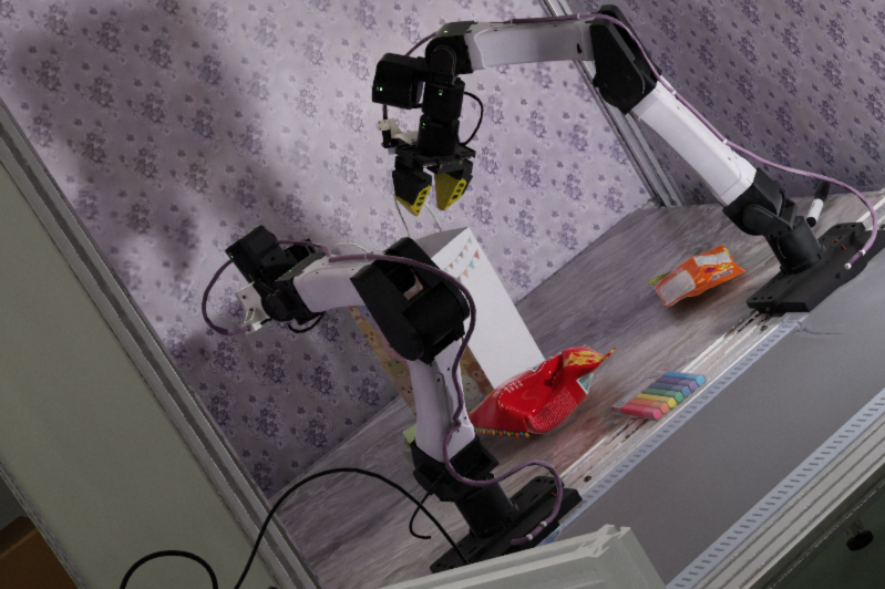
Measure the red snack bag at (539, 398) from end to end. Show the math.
Physical size ≈ 19.8 cm
Endpoints: (479, 432), (599, 366)
Size in pixels = √((599 − 479)² + (432 − 366)²) = 137 px
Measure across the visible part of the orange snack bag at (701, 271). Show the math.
Physical size ≈ 12.5 cm
Endpoints: (658, 293), (731, 257)
Size in pixels = √((731 − 658)² + (293 − 257)²) = 81 px
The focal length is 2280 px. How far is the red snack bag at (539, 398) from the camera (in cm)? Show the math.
Depth = focal length × physical size / size in pixels = 2280 × 19.8 / 137 = 329.5 cm
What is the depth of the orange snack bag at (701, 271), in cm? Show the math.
Depth = focal length × physical size / size in pixels = 2280 × 12.5 / 81 = 351.9 cm
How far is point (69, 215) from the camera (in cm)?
244.3
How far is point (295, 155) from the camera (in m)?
3.699
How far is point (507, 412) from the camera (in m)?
3.171
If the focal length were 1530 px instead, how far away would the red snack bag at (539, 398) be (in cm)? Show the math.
Depth = focal length × physical size / size in pixels = 1530 × 19.8 / 137 = 221.1 cm
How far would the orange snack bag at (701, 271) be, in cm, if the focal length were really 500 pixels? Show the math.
Depth = focal length × physical size / size in pixels = 500 × 12.5 / 81 = 77.2 cm
